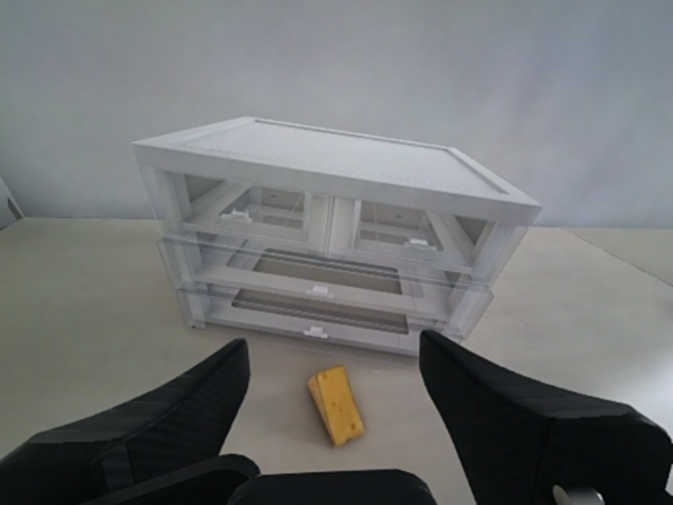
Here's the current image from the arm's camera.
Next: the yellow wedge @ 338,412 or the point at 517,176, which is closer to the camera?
The yellow wedge @ 338,412
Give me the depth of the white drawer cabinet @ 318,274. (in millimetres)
270 millimetres
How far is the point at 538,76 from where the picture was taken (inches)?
21.9 inches
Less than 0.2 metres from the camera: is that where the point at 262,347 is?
No
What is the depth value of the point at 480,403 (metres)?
0.070 metres
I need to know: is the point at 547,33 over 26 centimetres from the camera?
Yes
